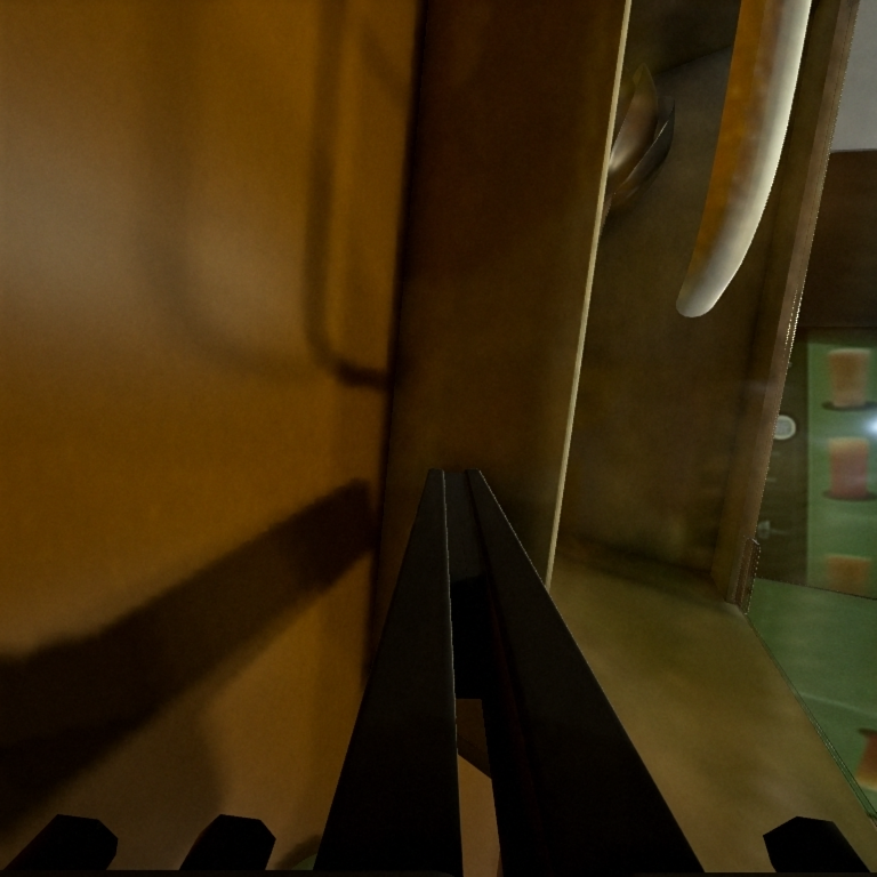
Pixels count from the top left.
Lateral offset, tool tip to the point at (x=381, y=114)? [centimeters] 1.9 cm to the left or so.
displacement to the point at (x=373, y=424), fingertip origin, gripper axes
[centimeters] 2.4 cm to the left, 2.0 cm up and 1.9 cm forward to get there.
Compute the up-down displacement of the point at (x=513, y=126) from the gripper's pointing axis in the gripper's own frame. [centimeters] That's 9.7 cm up, gripper frame.
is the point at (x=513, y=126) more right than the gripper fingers Yes
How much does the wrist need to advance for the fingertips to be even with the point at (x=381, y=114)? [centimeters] Around 2.7 cm to go.
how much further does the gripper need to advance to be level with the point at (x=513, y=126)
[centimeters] 2.0 cm.
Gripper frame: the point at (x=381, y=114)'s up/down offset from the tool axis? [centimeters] I'd say 10.4 cm up.
